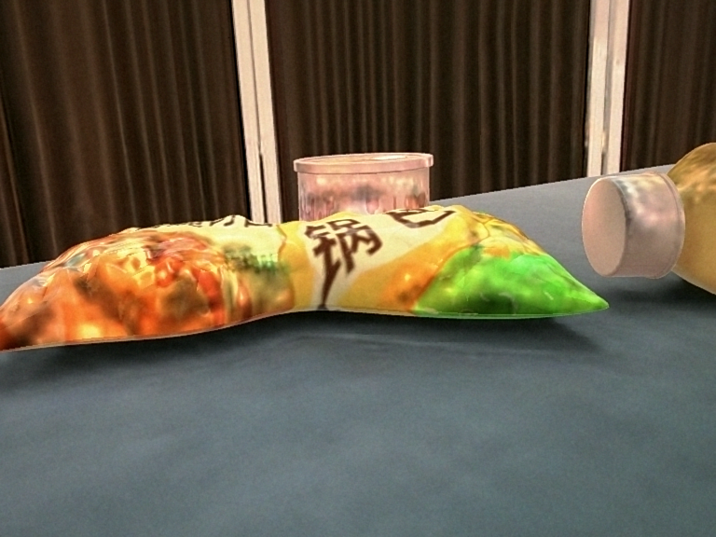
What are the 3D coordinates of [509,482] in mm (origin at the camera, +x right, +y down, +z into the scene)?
(30, 43, 114)

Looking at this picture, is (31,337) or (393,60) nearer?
(31,337)

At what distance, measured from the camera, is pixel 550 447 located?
12.6 centimetres

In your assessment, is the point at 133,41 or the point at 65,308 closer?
the point at 65,308

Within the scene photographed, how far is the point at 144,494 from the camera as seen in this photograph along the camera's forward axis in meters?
0.12

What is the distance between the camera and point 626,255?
198mm

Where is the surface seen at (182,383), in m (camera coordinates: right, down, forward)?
(-0.050, 0.033, 0.165)

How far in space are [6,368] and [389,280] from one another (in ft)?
0.41

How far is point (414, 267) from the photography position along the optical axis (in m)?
0.19

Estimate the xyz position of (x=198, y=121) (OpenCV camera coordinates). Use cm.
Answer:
(-23.2, -21.3, 83.5)

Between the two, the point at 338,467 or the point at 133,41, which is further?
the point at 133,41

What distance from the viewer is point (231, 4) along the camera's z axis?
2.794ft

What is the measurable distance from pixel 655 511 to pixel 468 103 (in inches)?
34.11

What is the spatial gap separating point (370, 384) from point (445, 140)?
0.81m

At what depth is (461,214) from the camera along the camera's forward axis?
0.20 m

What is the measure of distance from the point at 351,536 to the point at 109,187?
0.74 metres

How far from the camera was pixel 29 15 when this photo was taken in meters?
0.65

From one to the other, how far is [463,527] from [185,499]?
0.178ft

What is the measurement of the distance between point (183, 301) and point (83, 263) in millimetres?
33

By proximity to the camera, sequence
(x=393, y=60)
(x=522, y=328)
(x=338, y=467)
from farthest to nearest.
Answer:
(x=393, y=60) > (x=522, y=328) > (x=338, y=467)

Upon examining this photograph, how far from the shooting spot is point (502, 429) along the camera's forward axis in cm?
13.4

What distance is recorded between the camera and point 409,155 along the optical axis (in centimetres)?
38.2

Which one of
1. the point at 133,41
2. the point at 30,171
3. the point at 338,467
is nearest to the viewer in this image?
the point at 338,467
